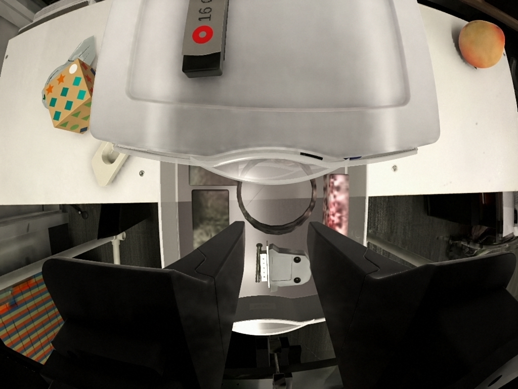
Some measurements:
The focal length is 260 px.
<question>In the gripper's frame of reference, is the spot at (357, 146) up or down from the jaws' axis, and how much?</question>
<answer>up: 3.6 centimeters</answer>
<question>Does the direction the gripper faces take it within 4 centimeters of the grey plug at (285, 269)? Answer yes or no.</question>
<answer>no</answer>
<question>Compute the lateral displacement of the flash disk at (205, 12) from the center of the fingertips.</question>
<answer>left: 3.1 centimeters</answer>
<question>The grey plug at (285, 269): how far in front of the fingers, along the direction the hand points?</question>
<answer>7.5 centimeters</answer>
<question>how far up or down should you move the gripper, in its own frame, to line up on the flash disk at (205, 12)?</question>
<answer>up: 9.6 centimeters</answer>
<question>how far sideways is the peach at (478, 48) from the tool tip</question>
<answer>right: 30.1 centimeters</answer>
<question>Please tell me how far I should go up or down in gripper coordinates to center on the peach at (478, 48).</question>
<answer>up: 16.5 centimeters</answer>
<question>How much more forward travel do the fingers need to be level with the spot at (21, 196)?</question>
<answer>16.0 centimeters</answer>
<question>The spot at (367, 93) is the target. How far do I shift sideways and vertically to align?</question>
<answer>right: 4.4 centimeters and up: 6.0 centimeters</answer>
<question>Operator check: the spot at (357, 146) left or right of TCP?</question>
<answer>right</answer>
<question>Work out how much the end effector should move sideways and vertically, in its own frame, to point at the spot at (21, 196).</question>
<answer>left: 35.8 centimeters and down: 4.4 centimeters</answer>
